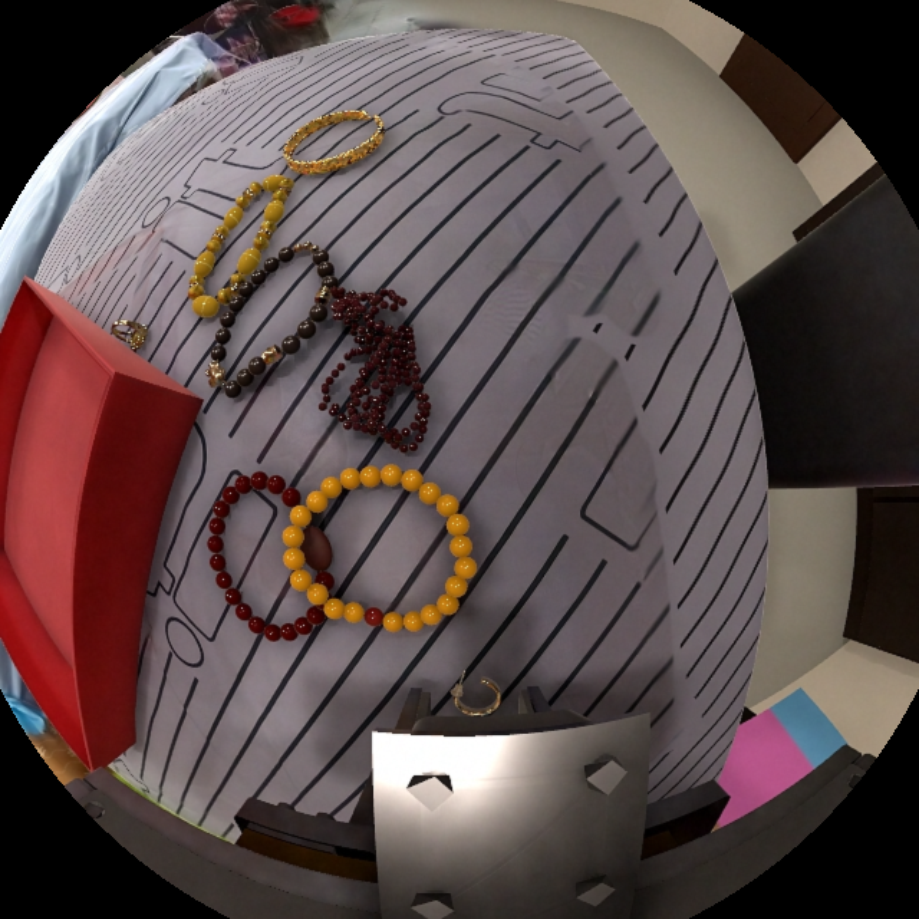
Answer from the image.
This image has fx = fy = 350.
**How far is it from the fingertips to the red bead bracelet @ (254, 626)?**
Estimated at 0.091 m.

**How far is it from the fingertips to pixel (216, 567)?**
Estimated at 0.115 m.

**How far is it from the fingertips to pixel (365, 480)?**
Estimated at 0.091 m.

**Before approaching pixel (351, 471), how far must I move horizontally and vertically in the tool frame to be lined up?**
The sideways and vertical offset from the gripper's axis to pixel (351, 471) is 0.043 m to the left and 0.085 m up.

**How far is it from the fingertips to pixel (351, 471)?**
Estimated at 0.096 m.

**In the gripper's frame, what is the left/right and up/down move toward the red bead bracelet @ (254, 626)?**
The gripper should go 0.088 m to the left and 0.022 m up.

